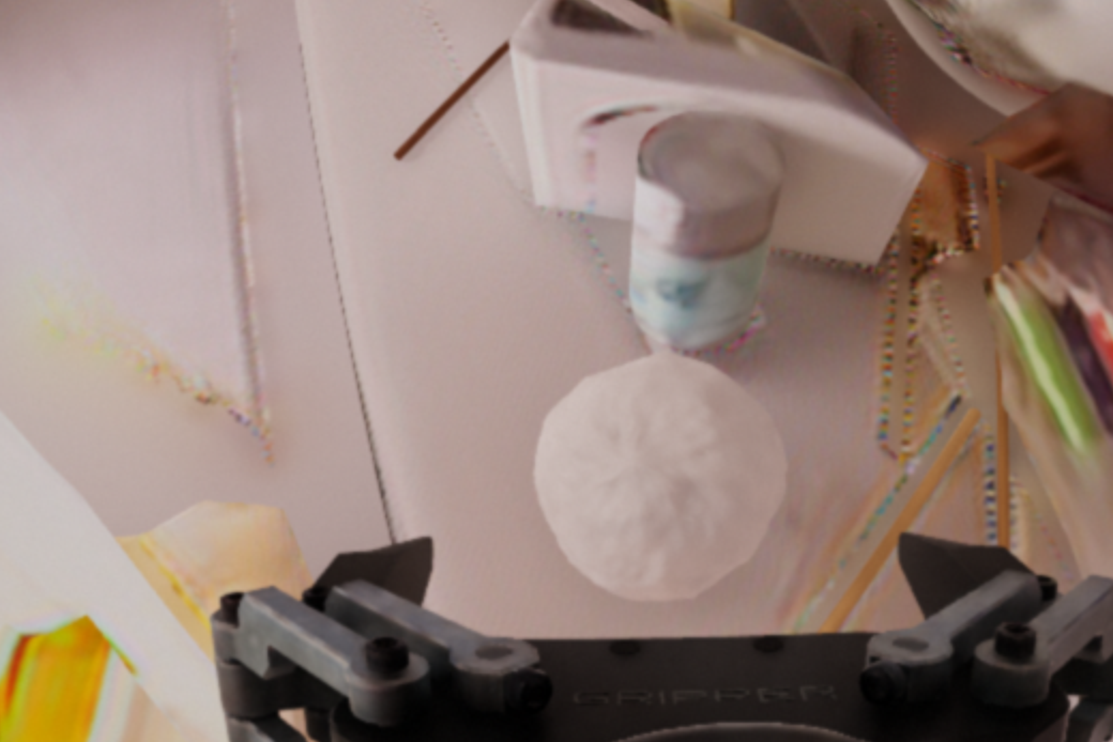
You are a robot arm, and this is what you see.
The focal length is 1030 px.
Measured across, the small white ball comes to 6.6 cm.
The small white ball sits 25.6 cm from the camera.
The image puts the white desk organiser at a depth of 33.4 cm.
